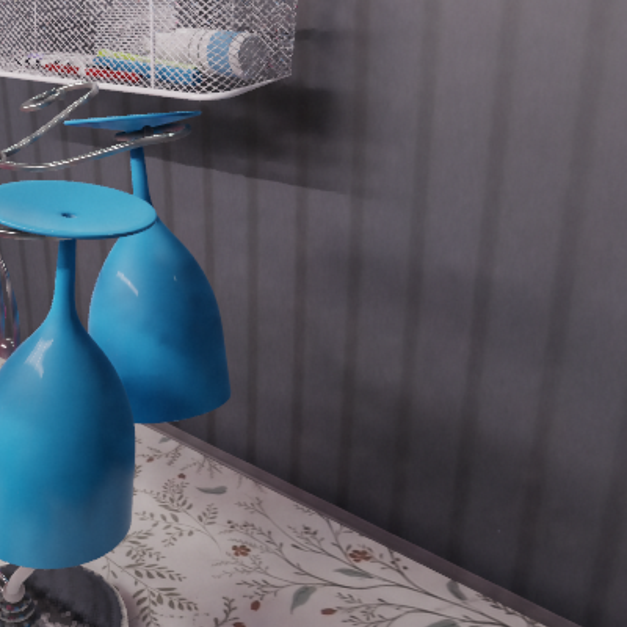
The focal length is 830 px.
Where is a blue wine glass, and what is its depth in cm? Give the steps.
Position in the image: (22, 514)
Opposite edges: (54, 568), (68, 182)
Size in pixels = sqrt((68 - 54)^2 + (568 - 182)^2) = 386 px
Real size ≈ 18.1 cm
Depth = focal length * real size / size in pixels = 830 * 18.1 / 386 = 38.9 cm
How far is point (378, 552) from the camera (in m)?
0.65
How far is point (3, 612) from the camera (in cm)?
54.4
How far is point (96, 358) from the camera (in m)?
0.38
